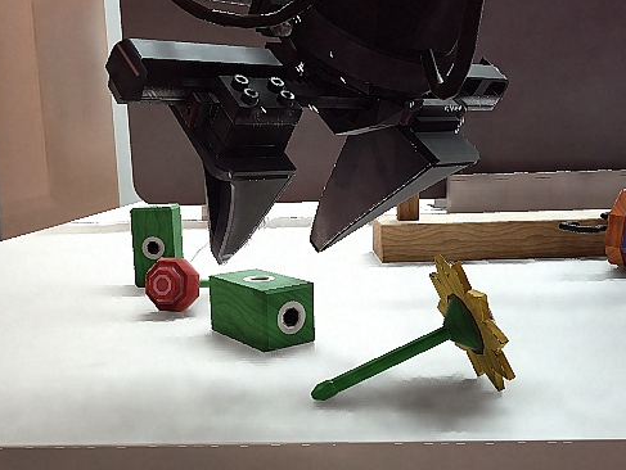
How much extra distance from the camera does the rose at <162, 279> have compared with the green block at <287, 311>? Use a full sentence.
The camera's distance to the rose at <162, 279> is greater than its distance to the green block at <287, 311> by 2.2 inches.
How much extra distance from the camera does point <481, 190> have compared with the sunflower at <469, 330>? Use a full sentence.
The camera's distance to point <481, 190> is greater than its distance to the sunflower at <469, 330> by 24.2 inches.
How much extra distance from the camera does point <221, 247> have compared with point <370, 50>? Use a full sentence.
The camera's distance to point <221, 247> is greater than its distance to point <370, 50> by 2.5 inches.
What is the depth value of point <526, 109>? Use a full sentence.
Along the camera's viewing axis, point <526, 109> is 33.9 inches out.
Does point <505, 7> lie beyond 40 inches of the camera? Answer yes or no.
No.
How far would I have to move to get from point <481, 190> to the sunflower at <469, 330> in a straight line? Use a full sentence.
From point <481, 190> to the sunflower at <469, 330> it is 25.2 inches.
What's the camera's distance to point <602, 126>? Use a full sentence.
The depth of point <602, 126> is 34.0 inches.
